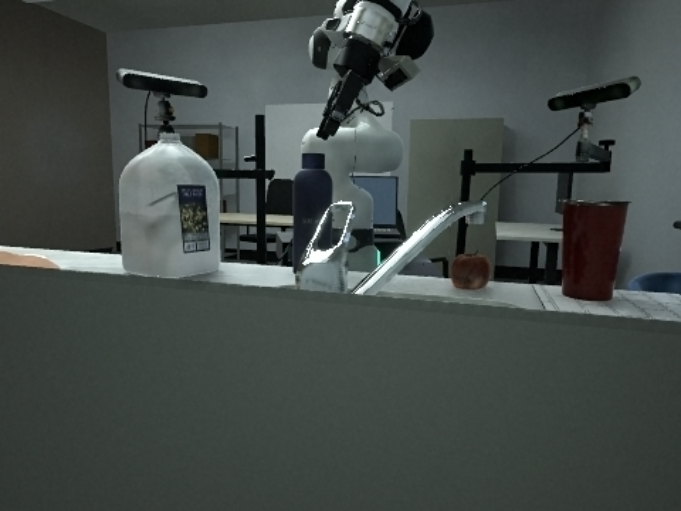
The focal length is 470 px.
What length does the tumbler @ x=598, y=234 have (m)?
0.140 meters

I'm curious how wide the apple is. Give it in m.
0.062 meters

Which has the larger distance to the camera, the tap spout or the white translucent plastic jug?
The white translucent plastic jug

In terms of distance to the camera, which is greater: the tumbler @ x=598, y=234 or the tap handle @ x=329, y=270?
The tumbler

